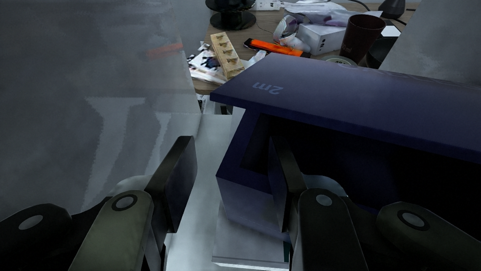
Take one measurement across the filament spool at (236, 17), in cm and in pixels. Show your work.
True size ~ 19.8 cm
Opposite edges: (209, 19), (255, 17)
Size in the image = sqrt((255 - 209)**2 + (19 - 17)**2) = 46 px
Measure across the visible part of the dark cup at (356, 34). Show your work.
True size ~ 8.4 cm
Opposite edges: (346, 27), (371, 45)
Size in the image = sqrt((371 - 346)**2 + (45 - 27)**2) = 31 px
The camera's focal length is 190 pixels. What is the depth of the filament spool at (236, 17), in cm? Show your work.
Depth = focal length * true size / size in the image = 190 * 19.8 / 46 = 81.8 cm
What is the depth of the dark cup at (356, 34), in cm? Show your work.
Depth = focal length * true size / size in the image = 190 * 8.4 / 31 = 51.5 cm
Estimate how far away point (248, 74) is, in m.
0.103
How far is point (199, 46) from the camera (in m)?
1.117
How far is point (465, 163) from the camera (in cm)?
14.2
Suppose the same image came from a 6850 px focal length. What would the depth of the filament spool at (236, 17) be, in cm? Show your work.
Depth = focal length * true size / size in the image = 6850 * 19.8 / 46 = 2948.5 cm
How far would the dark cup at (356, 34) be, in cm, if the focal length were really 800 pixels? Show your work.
Depth = focal length * true size / size in the image = 800 * 8.4 / 31 = 216.8 cm
